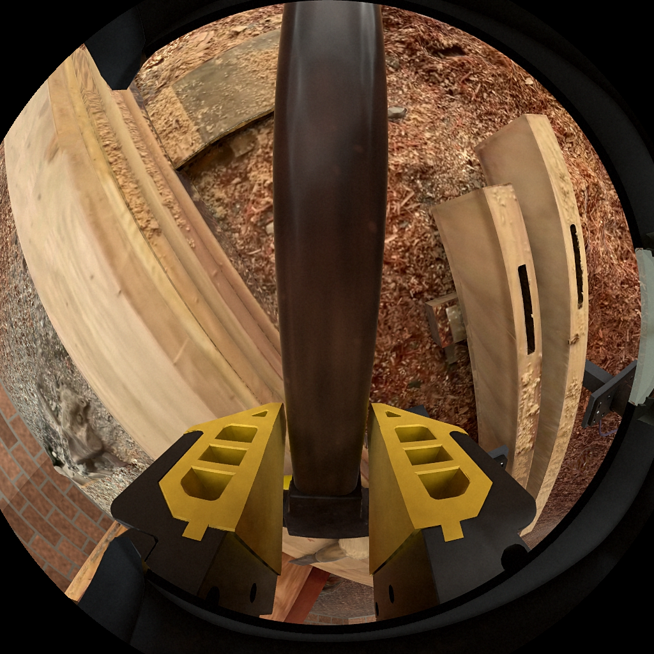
Depth comparison of the light wide wooden plank located at (67, 215) and the wooden rail located at (501, 340): the farther is the wooden rail.
Depth comparison of point (393, 452) and point (409, 254): the farther is point (409, 254).
Depth comparison of point (444, 335) and point (201, 232): the farther is point (444, 335).
Depth comparison of the flat wooden board located at (184, 110) and point (510, 226): the farther is the flat wooden board located at (184, 110).
Measured from the camera, point (531, 478) is 380 mm away.
Looking through the camera, point (413, 267) is about 407 mm away.
